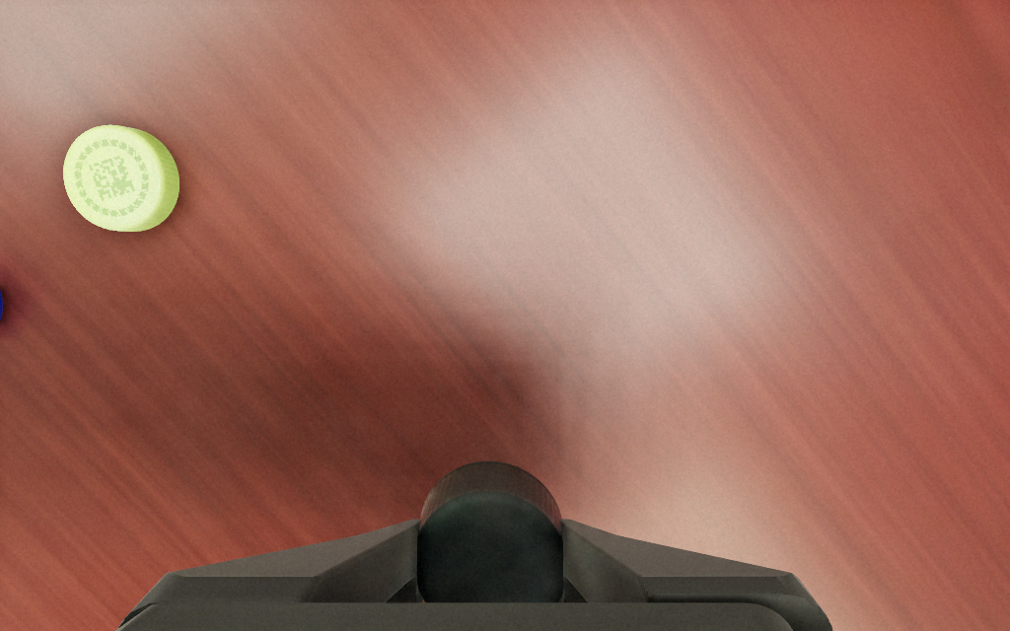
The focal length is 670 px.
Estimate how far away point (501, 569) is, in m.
0.135
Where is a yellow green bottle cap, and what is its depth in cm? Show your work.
Position in the image: (142, 175)
Edges: (121, 126), (121, 230)
Apparent span = 230 - 126 = 104 px
Physical span: about 3.0 cm
Distance from the camera = focal length * physical span / apparent span = 670 * 3.0 / 104 = 19.3 cm
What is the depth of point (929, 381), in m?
0.218
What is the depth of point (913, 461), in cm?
22.3
